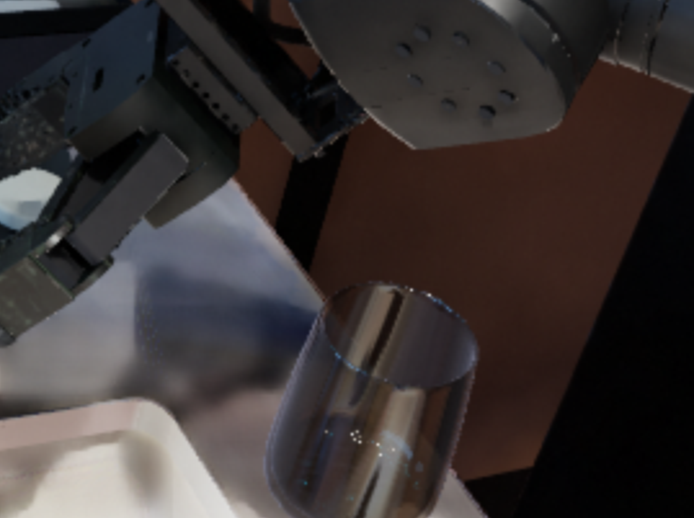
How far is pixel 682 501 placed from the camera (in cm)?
110.2

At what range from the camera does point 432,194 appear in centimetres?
156.9

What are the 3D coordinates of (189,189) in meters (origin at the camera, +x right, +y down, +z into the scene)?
(-0.062, -0.028, 0.752)

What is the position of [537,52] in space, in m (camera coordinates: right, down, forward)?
(0.060, -0.065, 0.609)

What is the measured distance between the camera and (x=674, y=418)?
109.9 centimetres

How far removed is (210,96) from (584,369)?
1.582ft

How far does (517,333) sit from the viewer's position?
1749 mm

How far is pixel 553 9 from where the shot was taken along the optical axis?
61.5 cm

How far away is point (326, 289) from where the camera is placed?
1.58 m

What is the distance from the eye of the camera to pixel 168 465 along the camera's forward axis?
87.5 centimetres

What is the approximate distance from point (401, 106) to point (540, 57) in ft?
0.25

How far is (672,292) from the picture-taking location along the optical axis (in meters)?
1.09

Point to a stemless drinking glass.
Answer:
(347, 429)
